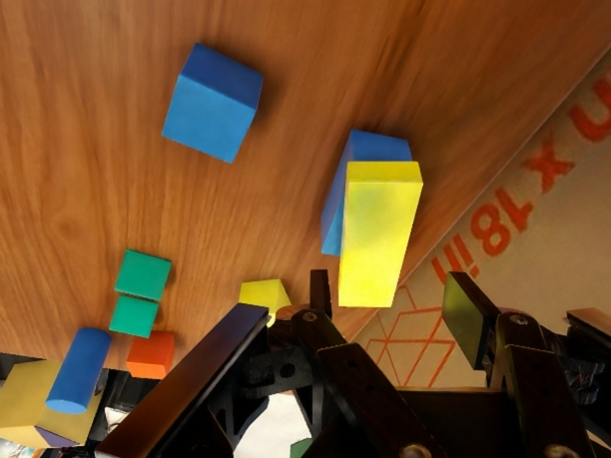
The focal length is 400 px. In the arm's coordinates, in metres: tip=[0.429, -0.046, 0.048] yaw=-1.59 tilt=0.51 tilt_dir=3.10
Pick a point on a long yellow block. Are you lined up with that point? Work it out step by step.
Long yellow block: at (375, 240)
Going straight down, the gripper lands at: (378, 246)
Error right in the image: about -0.002 m
Error up in the image: about 0.004 m
Image right, in the arm's axes = (cos(yaw), sin(yaw)) = (cos(-1.59), sin(-1.59)) = (-0.019, -1.000)
Image up, in the arm's axes = (-sin(yaw), cos(yaw)) = (1.000, -0.019)
Move = error right * image right + error up * image up = -0.002 * (-0.019, -1.000) + 0.004 * (1.000, -0.019) = (0.004, 0.002) m
Goal = tip + move = (0.429, -0.046) + (0.004, 0.002) = (0.433, -0.044) m
Length of the move = sqrt(0.004^2 + 0.002^2) = 0.004 m
Lined up (within 0.02 m)? 0.004 < 0.02, so yes
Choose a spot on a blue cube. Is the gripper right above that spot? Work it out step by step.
Blue cube: at (211, 129)
Going straight down, the gripper lands at: (378, 246)
Error right in the image: about -0.071 m
Error up in the image: about 0.053 m
Image right, in the arm's axes = (cos(yaw), sin(yaw)) = (cos(-1.59), sin(-1.59)) = (-0.019, -1.000)
Image up, in the arm's axes = (-sin(yaw), cos(yaw)) = (1.000, -0.019)
Move = error right * image right + error up * image up = -0.071 * (-0.019, -1.000) + 0.053 * (1.000, -0.019) = (0.054, 0.070) m
Goal = tip + move = (0.429, -0.046) + (0.054, 0.070) = (0.483, 0.024) m
Length of the move = sqrt(0.054^2 + 0.070^2) = 0.088 m
Lined up (within 0.02 m)? 0.088 >= 0.02, so no
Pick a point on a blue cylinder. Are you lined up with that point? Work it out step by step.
Blue cylinder: at (74, 374)
Going straight down, the gripper lands at: (378, 246)
Error right in the image: about -0.214 m
Error up in the image: about -0.161 m
Image right, in the arm's axes = (cos(yaw), sin(yaw)) = (cos(-1.59), sin(-1.59)) = (-0.019, -1.000)
Image up, in the arm's axes = (-sin(yaw), cos(yaw)) = (1.000, -0.019)
Move = error right * image right + error up * image up = -0.214 * (-0.019, -1.000) + (-0.161) * (1.000, -0.019) = (-0.157, 0.217) m
Goal = tip + move = (0.429, -0.046) + (-0.157, 0.217) = (0.272, 0.171) m
Length of the move = sqrt((-0.157)^2 + 0.217^2) = 0.268 m
Lined up (within 0.02 m)? 0.268 >= 0.02, so no
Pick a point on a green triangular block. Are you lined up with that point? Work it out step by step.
Green triangular block: at (151, 276)
Going straight down, the gripper lands at: (378, 246)
Error right in the image: about -0.137 m
Error up in the image: about -0.073 m
Image right, in the arm's axes = (cos(yaw), sin(yaw)) = (cos(-1.59), sin(-1.59)) = (-0.019, -1.000)
Image up, in the arm's axes = (-sin(yaw), cos(yaw)) = (1.000, -0.019)
Move = error right * image right + error up * image up = -0.137 * (-0.019, -1.000) + (-0.073) * (1.000, -0.019) = (-0.070, 0.138) m
Goal = tip + move = (0.429, -0.046) + (-0.070, 0.138) = (0.359, 0.092) m
Length of the move = sqrt((-0.070)^2 + 0.138^2) = 0.155 m
Lined up (within 0.02 m)? 0.155 >= 0.02, so no
